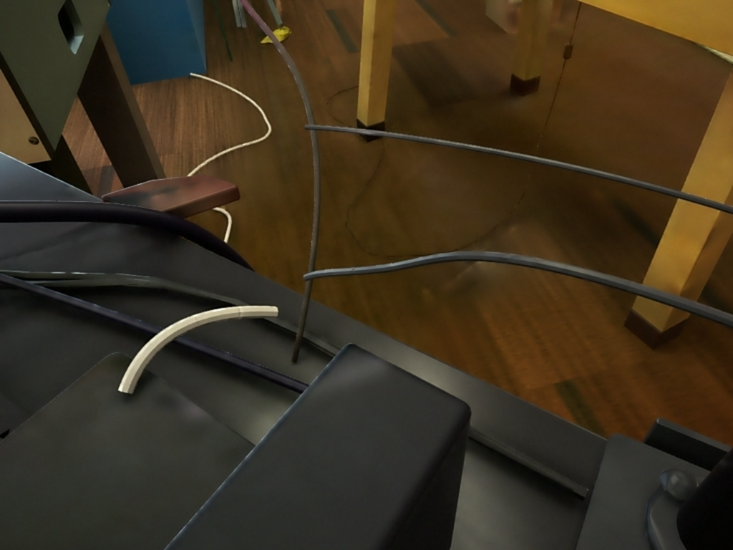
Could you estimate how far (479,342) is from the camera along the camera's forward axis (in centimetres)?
119.7

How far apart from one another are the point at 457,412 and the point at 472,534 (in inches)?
4.49

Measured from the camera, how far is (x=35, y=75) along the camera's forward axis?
0.791 metres

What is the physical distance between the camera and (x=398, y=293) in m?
1.322

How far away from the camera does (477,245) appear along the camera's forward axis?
142.9cm

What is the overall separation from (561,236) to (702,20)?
705 millimetres

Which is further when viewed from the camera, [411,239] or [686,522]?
[411,239]

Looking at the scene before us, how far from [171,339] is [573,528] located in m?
0.183

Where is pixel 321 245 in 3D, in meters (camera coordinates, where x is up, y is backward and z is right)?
(0.080, -1.468, -0.124)

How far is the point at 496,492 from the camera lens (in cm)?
22.9

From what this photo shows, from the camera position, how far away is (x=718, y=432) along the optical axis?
3.316 feet

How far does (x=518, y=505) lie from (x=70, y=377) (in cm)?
23.5

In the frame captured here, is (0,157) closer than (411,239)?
Yes

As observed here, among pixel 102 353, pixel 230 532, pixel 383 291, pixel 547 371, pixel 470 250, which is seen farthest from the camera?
pixel 470 250

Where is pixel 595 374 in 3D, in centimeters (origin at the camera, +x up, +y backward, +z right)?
(-20.9, -111.9, 48.2)

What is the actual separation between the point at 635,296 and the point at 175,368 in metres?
1.228

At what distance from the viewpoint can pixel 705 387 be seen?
108.1 cm

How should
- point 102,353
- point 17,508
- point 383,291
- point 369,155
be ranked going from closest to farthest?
point 17,508
point 102,353
point 383,291
point 369,155

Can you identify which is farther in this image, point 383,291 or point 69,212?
point 383,291

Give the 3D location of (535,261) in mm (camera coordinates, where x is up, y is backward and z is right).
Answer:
(4, -166, 53)

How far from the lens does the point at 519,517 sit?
0.725ft

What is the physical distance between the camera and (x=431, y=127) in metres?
1.888
